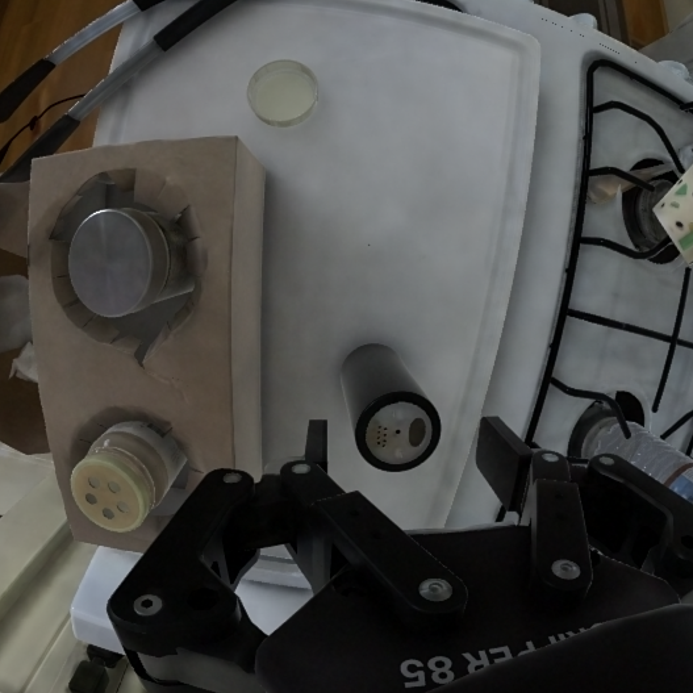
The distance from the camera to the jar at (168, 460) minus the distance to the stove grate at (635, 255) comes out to -7.8 cm.
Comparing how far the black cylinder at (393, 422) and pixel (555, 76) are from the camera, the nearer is the black cylinder at (393, 422).
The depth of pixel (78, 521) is 19.4 cm.
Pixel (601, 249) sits 31.7 cm from the camera.
